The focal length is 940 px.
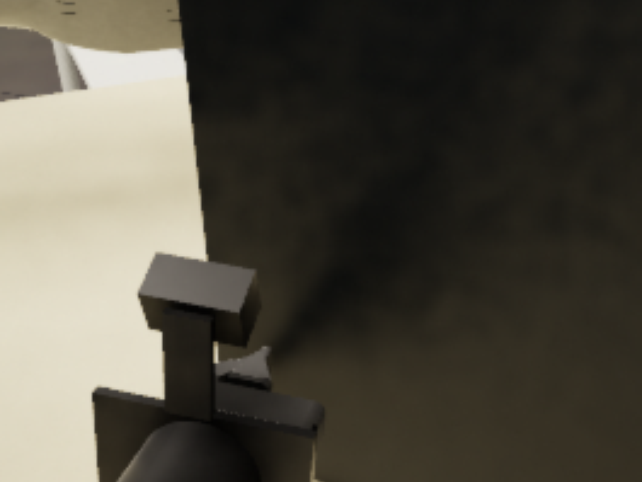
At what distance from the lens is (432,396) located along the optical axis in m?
0.468

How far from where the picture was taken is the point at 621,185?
35.2cm

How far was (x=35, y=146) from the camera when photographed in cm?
85.1

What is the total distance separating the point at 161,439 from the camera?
1.327 ft

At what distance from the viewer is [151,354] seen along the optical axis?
648 millimetres

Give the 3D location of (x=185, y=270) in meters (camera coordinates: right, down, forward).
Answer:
(-0.054, 0.012, 0.383)

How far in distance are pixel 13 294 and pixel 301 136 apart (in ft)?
1.188

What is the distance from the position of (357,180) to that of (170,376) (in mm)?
116

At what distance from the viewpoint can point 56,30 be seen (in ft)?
2.373

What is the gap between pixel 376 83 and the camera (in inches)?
15.08

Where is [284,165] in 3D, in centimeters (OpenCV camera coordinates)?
(-1.6, -3.3, 43.2)

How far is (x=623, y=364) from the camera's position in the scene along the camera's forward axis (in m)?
0.396

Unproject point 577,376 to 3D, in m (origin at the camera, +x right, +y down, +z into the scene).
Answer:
(0.115, 0.061, 0.413)

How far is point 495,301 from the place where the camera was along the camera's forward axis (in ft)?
1.356
